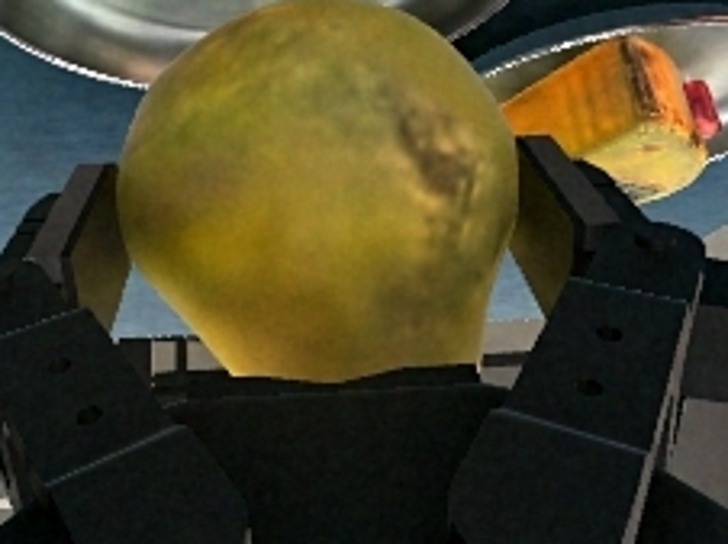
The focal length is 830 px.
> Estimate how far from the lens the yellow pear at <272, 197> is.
I'd say 12.4 cm.
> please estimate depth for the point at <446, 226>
Somewhere near 13.1 cm.
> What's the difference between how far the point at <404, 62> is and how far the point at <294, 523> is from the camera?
Depth difference is 5.5 cm.
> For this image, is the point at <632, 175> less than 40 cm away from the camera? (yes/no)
yes
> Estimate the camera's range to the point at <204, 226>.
12.9 cm or so.
